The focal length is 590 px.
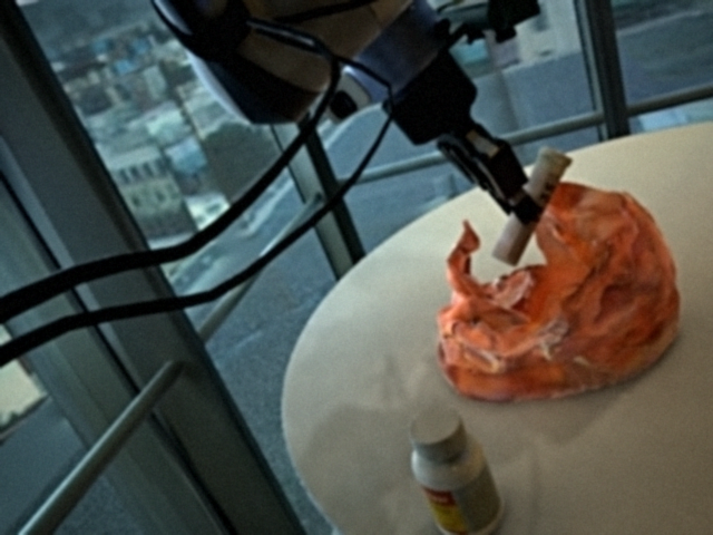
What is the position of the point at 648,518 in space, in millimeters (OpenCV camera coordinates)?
(202, 174, 410)

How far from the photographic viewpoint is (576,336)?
1.598ft

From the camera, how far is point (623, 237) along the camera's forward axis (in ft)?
1.715

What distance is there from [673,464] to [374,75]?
36.2cm

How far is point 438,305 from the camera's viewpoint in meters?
0.773

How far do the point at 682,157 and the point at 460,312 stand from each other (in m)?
0.559

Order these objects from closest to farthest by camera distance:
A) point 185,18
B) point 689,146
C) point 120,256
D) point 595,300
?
point 120,256
point 185,18
point 595,300
point 689,146

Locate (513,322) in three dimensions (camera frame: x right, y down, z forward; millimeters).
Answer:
(138, 48, 520)

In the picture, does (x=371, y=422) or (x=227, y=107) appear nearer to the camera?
(x=227, y=107)

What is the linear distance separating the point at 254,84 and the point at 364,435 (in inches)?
14.64

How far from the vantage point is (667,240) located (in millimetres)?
711

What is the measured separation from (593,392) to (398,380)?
20.9 centimetres

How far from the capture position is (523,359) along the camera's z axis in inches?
20.43

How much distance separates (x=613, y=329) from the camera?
0.504 metres

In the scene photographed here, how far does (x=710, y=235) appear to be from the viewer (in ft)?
2.251

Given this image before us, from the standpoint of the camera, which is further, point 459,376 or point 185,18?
point 459,376

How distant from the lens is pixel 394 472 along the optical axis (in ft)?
1.765

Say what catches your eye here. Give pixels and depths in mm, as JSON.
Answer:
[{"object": "small tube", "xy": [520, 236], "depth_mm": 570}, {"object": "white bottle", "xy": [471, 489], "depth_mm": 424}, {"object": "orange bag", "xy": [494, 347], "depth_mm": 495}]
